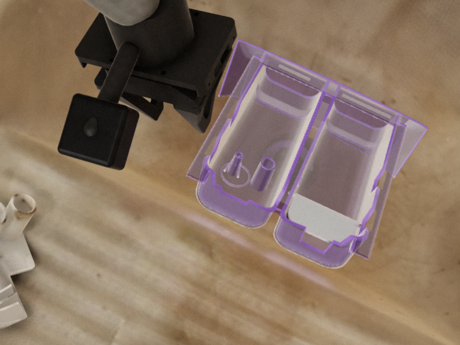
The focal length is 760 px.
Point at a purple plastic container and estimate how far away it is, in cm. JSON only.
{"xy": [335, 158], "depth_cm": 81.4}
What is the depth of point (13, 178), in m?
0.616
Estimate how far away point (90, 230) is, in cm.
61.3
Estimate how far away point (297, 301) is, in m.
0.632
